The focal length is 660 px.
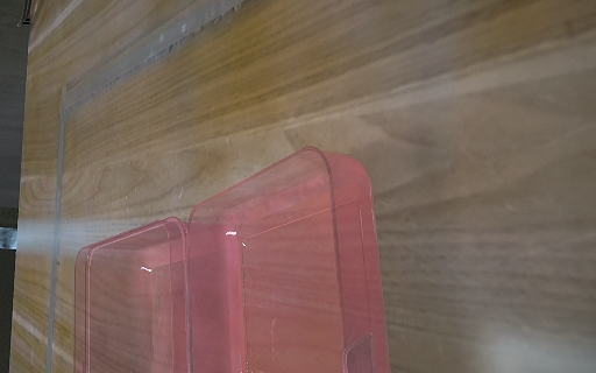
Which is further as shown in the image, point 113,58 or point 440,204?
point 113,58

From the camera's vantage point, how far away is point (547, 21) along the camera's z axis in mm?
185

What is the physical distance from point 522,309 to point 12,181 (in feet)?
6.486

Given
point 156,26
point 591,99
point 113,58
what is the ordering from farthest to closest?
point 113,58, point 156,26, point 591,99

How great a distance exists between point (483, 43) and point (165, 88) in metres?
0.272

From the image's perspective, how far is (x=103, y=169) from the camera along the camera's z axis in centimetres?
54.5

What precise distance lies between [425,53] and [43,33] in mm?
674

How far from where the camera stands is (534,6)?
0.622 ft

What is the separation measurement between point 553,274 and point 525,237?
0.044 ft

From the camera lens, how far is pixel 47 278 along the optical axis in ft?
2.278

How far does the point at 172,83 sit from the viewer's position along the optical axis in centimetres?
42.4

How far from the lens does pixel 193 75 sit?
39.6 cm

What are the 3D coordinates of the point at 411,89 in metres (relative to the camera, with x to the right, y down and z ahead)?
(0.040, -0.034, 0.232)

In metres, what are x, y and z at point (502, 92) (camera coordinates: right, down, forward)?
(0.061, -0.028, 0.198)

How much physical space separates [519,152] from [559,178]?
1.6cm

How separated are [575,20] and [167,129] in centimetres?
29.7

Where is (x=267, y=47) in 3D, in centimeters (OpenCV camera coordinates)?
(-1.5, -6.8, 32.2)

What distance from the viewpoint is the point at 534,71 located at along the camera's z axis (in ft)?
0.617

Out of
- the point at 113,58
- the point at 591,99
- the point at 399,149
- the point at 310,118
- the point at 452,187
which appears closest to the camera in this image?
the point at 591,99

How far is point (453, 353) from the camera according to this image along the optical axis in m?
0.208

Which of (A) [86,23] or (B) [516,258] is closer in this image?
(B) [516,258]

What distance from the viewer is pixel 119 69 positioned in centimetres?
52.3

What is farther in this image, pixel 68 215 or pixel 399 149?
pixel 68 215
